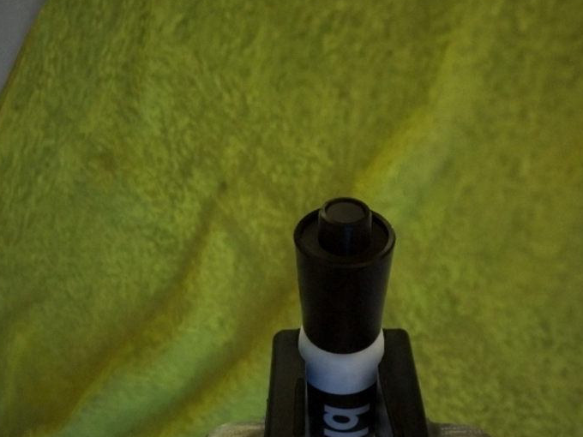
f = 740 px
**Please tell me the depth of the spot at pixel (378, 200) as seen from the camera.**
That's 24.3 centimeters.

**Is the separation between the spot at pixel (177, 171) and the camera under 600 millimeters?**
yes

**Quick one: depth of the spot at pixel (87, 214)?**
Somewhere near 34.9 centimeters.

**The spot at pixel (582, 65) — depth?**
Maybe 20.9 centimeters.

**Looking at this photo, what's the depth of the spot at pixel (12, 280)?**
I'd say 38.8 centimeters.

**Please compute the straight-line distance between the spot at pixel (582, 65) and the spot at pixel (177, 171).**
I'd say 16.8 centimeters.

